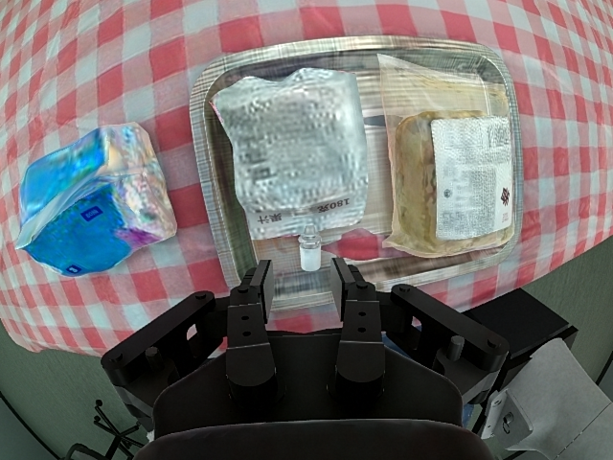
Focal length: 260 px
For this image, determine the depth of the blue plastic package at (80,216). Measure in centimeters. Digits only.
13.3
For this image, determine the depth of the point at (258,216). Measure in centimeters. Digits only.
16.9
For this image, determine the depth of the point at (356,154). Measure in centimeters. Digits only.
15.6
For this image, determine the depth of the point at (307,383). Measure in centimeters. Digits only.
6.1
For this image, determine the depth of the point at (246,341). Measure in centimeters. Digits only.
7.0
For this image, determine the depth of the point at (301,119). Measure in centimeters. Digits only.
15.0
